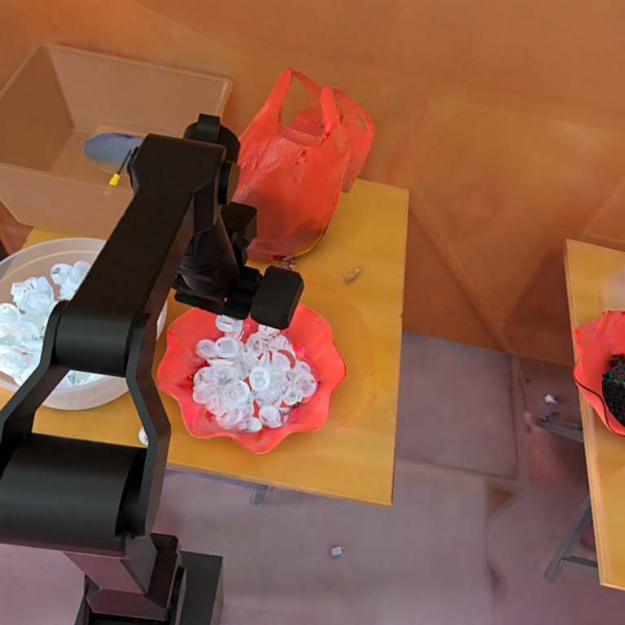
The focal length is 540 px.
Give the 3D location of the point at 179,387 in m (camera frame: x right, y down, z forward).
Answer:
(-0.170, 0.096, 0.689)

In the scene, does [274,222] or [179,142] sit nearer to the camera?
[179,142]

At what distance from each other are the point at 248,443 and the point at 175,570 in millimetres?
184

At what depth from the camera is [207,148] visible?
1.353ft

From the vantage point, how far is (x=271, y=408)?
67.5cm

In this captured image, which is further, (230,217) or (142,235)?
(230,217)

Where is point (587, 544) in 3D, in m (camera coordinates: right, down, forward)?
(0.596, 0.503, 1.165)

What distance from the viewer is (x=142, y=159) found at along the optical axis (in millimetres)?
394

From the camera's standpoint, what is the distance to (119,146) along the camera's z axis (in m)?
0.935

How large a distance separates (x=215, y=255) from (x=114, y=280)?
202mm

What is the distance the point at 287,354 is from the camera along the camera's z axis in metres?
0.730

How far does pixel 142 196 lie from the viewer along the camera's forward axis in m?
0.370

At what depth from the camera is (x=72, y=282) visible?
0.719 metres

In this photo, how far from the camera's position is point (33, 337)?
690 millimetres

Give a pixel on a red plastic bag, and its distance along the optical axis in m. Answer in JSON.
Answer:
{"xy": [291, 163], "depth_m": 0.756}

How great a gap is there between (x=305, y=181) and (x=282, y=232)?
9.5cm

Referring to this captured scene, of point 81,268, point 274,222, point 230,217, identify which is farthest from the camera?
point 274,222

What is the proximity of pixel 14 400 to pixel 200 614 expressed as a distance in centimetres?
42.3
